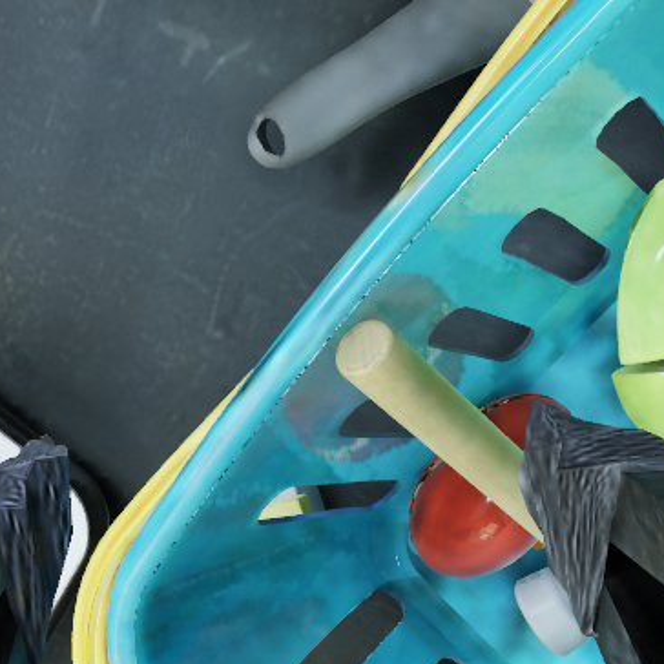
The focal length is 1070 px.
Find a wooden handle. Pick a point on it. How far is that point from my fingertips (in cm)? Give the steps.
Where the fingertips would meet: pixel (290, 446), depth ≈ 14.8 cm
Wooden handle: pixel (453, 436), depth ≈ 25.0 cm
Ahead = object depth - fingertip depth = 25.0 - 14.8 = 10.2 cm
Right of the fingertips ≈ 4.5 cm
Down from the fingertips ≈ -0.1 cm
Total distance = √(ahead² + right² + down²) = √(10.2² + 4.5² + (-0.1)²) = 11.1 cm
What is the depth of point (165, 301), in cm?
39.1
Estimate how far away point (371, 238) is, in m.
0.224
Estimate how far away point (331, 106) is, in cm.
31.7
